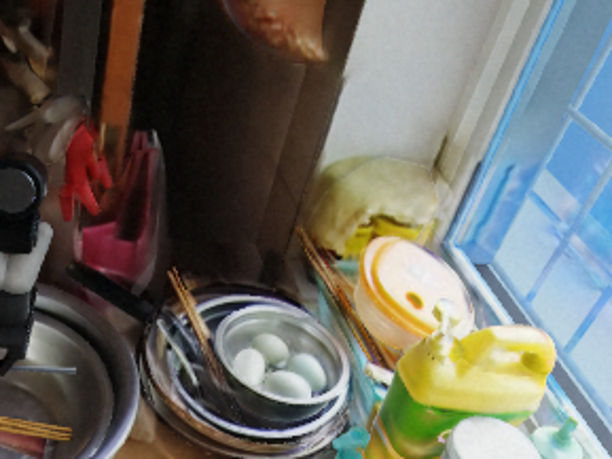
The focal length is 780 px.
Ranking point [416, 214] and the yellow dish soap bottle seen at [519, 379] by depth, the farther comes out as point [416, 214].
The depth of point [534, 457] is 82 centimeters.
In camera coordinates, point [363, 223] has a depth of 115 centimeters.
